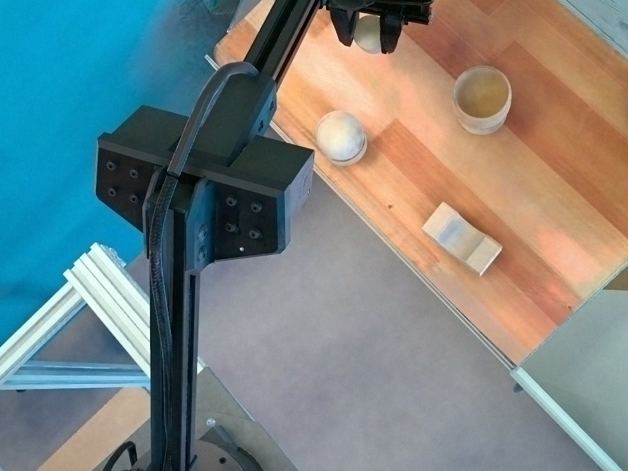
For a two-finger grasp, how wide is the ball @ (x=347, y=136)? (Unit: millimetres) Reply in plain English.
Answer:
About 41 mm, judging by the image.
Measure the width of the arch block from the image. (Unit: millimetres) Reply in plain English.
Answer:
Just about 30 mm.
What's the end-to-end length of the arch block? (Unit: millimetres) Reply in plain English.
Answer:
It's about 62 mm long.
